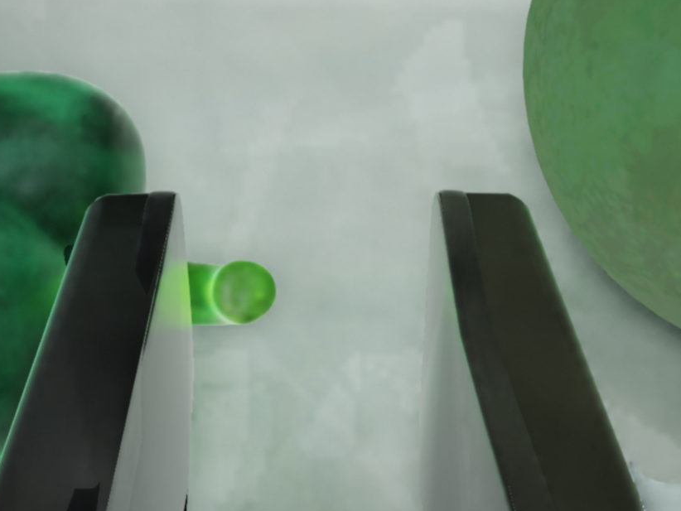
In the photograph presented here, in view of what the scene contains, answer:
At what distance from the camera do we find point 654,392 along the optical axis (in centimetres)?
13.6

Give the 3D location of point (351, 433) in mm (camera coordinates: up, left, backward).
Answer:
(-23, -1, -131)

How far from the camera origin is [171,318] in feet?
0.23

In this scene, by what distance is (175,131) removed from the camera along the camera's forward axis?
0.16 m

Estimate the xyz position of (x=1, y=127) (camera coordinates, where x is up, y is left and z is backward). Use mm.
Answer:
(13, 34, -101)

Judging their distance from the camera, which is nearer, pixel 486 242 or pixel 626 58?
pixel 486 242

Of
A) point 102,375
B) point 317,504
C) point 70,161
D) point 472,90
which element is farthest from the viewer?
point 472,90

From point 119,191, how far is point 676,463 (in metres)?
0.08

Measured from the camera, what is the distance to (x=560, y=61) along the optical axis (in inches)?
4.53

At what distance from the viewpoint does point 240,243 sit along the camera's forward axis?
5.89 inches

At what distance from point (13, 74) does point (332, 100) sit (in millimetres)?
70

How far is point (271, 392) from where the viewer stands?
134 mm

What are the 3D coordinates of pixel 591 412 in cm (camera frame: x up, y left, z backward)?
(-0.8, -1.3, -5.5)

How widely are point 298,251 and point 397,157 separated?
0.02 m

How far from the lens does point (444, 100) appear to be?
170mm

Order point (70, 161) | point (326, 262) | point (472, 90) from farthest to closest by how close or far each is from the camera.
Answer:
1. point (472, 90)
2. point (326, 262)
3. point (70, 161)

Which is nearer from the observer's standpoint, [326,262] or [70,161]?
[70,161]

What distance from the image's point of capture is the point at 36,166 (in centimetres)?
10.0

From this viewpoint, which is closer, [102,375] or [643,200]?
[102,375]

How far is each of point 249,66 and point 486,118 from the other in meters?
0.04

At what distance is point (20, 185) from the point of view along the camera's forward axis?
0.327 feet

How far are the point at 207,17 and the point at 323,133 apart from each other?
36 mm

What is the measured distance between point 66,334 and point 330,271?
0.09 metres
